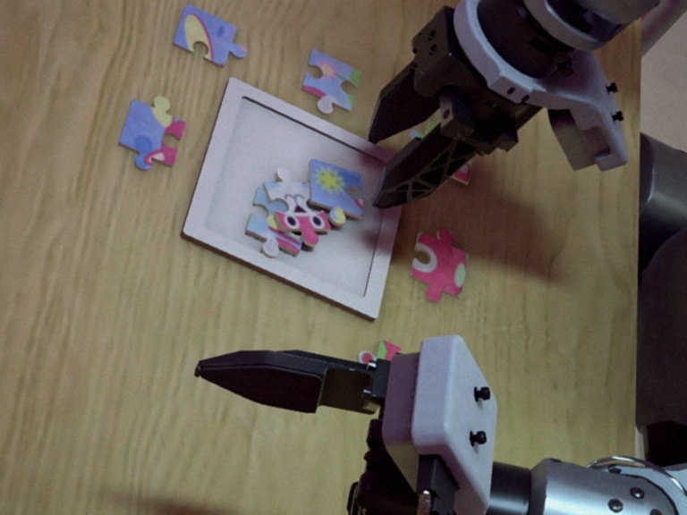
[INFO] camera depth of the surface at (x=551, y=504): 0.762 meters.
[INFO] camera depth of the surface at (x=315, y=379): 0.803 meters.
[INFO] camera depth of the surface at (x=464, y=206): 1.068 meters.
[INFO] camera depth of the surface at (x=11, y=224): 0.932 meters.
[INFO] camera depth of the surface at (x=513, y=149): 1.107 meters.
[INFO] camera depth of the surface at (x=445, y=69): 0.934 meters.
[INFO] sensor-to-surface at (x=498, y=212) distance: 1.077 meters.
